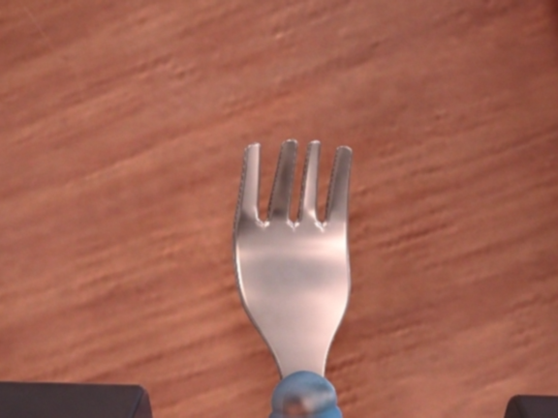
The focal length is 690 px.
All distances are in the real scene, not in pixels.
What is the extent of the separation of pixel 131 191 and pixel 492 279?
0.108 m

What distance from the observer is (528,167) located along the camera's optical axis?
200 mm

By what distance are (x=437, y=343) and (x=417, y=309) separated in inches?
0.46

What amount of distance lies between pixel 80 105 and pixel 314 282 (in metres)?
0.094

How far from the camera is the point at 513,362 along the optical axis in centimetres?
20.1

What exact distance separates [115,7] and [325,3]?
61 millimetres

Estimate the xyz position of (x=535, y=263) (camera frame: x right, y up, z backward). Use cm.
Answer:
(7.4, -1.6, -20.1)

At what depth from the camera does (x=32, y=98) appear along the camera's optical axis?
20.0cm

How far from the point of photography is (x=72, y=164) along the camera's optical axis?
200 millimetres

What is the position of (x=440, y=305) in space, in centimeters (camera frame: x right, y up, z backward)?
(4.7, -2.8, -20.1)

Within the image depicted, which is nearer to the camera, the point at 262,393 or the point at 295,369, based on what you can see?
the point at 295,369

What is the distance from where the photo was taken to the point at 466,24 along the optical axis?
0.199 m

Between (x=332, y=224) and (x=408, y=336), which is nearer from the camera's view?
(x=332, y=224)

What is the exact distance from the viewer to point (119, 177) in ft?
0.657

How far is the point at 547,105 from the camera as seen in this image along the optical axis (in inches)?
7.86

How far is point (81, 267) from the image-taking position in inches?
7.91
